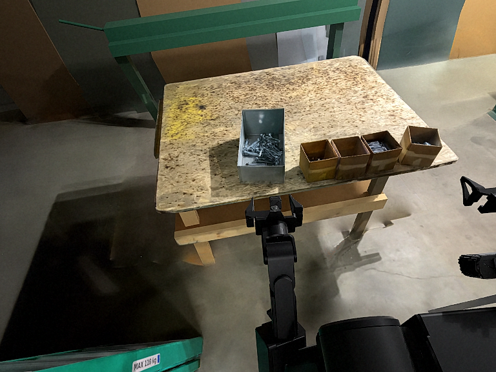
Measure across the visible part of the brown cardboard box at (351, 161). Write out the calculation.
Actual size ≈ 16.0 cm
Edges: (349, 136), (353, 178)
Size in pixels = √((353 − 349)² + (178 − 136)²) = 42 px
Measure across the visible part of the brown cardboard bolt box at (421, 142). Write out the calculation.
Actual size ≈ 15.2 cm
Edges: (419, 166), (423, 127)
Size in pixels = √((423 − 419)² + (166 − 127)²) = 39 px
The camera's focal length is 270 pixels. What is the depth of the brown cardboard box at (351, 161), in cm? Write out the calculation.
Depth = focal length × actual size / size in pixels = 270 × 16.0 / 42 = 102.9 cm
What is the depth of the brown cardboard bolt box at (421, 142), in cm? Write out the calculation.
Depth = focal length × actual size / size in pixels = 270 × 15.2 / 39 = 105.2 cm
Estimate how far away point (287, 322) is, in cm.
61.1
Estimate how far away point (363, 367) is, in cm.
34.6
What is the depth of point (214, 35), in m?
2.218
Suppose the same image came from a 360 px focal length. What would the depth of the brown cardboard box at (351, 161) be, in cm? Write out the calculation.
Depth = focal length × actual size / size in pixels = 360 × 16.0 / 42 = 137.1 cm
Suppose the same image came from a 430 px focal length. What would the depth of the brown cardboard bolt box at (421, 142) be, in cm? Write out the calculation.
Depth = focal length × actual size / size in pixels = 430 × 15.2 / 39 = 167.6 cm
